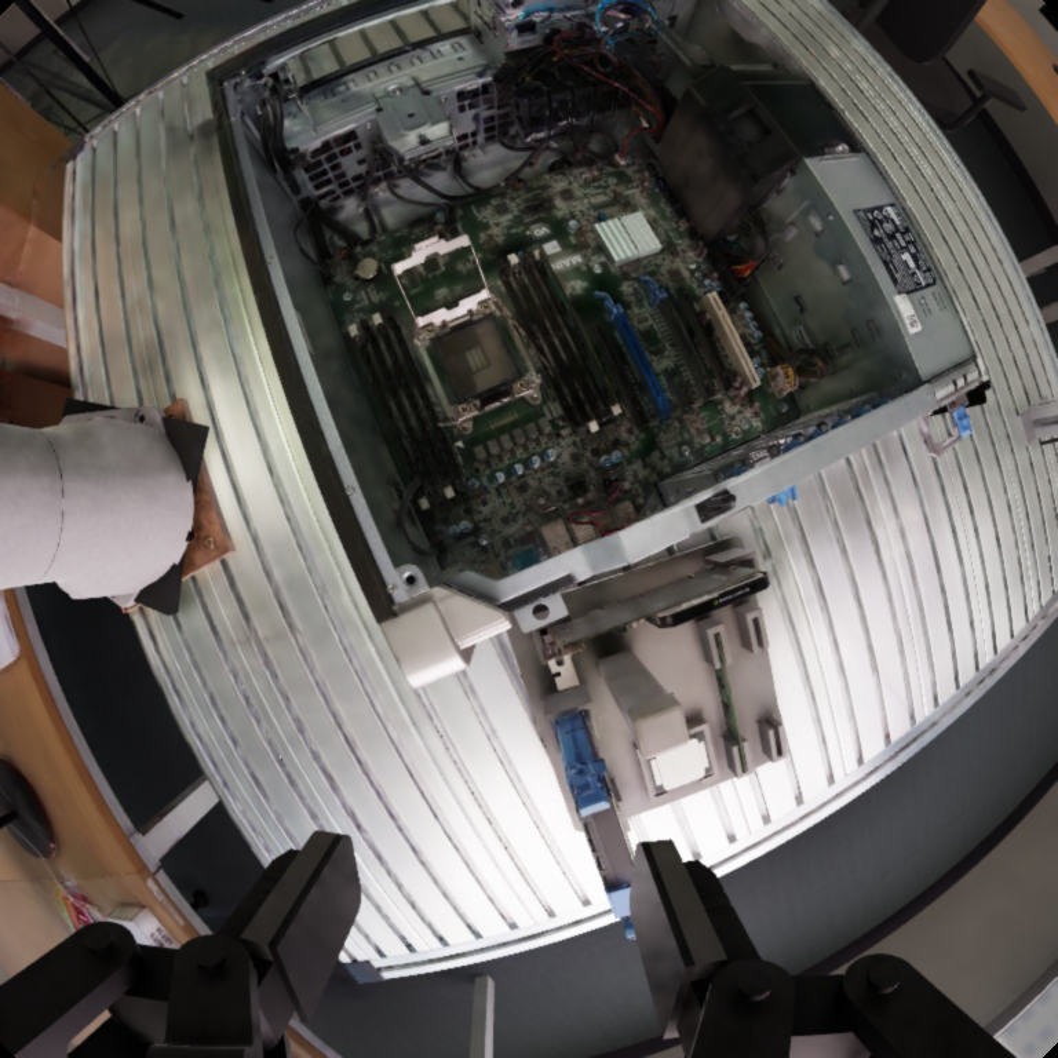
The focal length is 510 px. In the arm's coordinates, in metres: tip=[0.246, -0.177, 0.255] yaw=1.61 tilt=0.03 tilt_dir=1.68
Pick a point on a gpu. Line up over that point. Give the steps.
Gpu: pixel (667, 612)
Going straight down, the gripper lands at: (509, 612)
Gap right in the picture ≈ 0.105 m
Gap up in the picture ≈ 0.012 m
Picture right, in the arm's axes = (cos(yaw), sin(yaw)) = (cos(1.61), sin(1.61)) = (-0.039, 0.999)
Picture up, in the arm's axes = (-sin(yaw), cos(yaw)) = (-0.999, -0.039)
Move = gap right × picture right + gap up × picture up = 0.105 × (-0.039, 0.999) + 0.012 × (-0.999, -0.039) = (-0.016, 0.104) m
Target = tip + move = (0.246, -0.177) + (-0.016, 0.104) = (0.230, -0.073) m
Length of the move = √((-0.016)² + 0.104²) = 0.105 m
Lined up already (within 0.02 m)? 0.105 ≥ 0.02, so no
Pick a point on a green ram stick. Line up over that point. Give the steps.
Green ram stick: pixel (733, 733)
Going straight down, the gripper lands at: (509, 612)
Gap right in the picture ≈ 0.190 m
Gap up in the picture ≈ -0.110 m
Picture right, in the arm's axes = (cos(yaw), sin(yaw)) = (cos(1.61), sin(1.61)) = (-0.039, 0.999)
Picture up, in the arm's axes = (-sin(yaw), cos(yaw)) = (-0.999, -0.039)
Move = gap right × picture right + gap up × picture up = 0.190 × (-0.039, 0.999) + (-0.110) × (-0.999, -0.039) = (0.102, 0.194) m
Target = tip + move = (0.246, -0.177) + (0.102, 0.194) = (0.348, 0.017) m
Length of the move = √(0.102² + 0.194²) = 0.219 m
Lined up already (within 0.02 m)? 0.219 ≥ 0.02, so no
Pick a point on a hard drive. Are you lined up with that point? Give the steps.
Hard drive: pixel (617, 867)
Going straight down, the gripper lands at: (509, 612)
Gap right in the picture ≈ 0.064 m
Gap up in the picture ≈ -0.131 m
Picture right, in the arm's axes = (cos(yaw), sin(yaw)) = (cos(1.61), sin(1.61)) = (-0.039, 0.999)
Picture up, in the arm's axes = (-sin(yaw), cos(yaw)) = (-0.999, -0.039)
Move = gap right × picture right + gap up × picture up = 0.064 × (-0.039, 0.999) + (-0.131) × (-0.999, -0.039) = (0.128, 0.069) m
Target = tip + move = (0.246, -0.177) + (0.128, 0.069) = (0.374, -0.108) m
Length of the move = √(0.128² + 0.069²) = 0.145 m
Lined up (within 0.02 m)? 0.145 ≥ 0.02, so no
